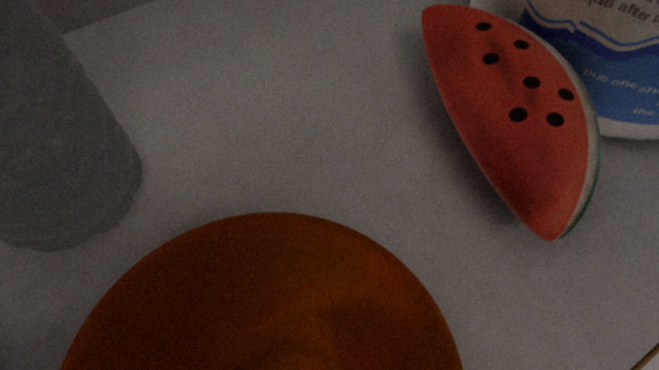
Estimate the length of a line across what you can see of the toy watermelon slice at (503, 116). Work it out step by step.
Real size ≈ 5.2 cm
Endpoints: (463, 141), (576, 73)
Size in the image = √((576 − 463)² + (141 − 73)²) = 132 px
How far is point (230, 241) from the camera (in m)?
0.10
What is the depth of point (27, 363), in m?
0.16
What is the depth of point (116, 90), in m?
0.23
